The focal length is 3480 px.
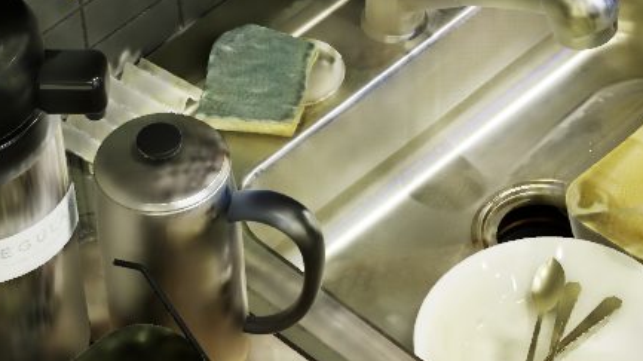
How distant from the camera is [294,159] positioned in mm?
2765

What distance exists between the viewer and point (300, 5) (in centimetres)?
286.8

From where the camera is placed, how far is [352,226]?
2.859 m

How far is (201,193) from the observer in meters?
2.433

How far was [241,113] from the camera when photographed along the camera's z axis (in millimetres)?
2756

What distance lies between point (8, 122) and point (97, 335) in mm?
359

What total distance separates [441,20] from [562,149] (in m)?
0.164

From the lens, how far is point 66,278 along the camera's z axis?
96.47 inches

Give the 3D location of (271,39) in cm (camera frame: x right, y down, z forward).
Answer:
(-4.1, -11.4, 280.9)

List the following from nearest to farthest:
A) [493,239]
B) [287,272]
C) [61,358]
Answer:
[61,358] → [287,272] → [493,239]

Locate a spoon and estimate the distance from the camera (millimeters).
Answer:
(551, 283), 2790 millimeters

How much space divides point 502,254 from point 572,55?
26.0cm

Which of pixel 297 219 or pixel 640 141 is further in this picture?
pixel 640 141

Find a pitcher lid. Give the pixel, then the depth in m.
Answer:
(147, 176), 2.438 m

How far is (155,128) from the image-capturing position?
244.8 centimetres

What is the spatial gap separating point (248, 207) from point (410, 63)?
40.0cm

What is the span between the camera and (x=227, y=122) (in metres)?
2.755

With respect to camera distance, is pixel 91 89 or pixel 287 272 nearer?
pixel 91 89

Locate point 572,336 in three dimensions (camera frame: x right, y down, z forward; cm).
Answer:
(19.8, 12.3, 274.4)
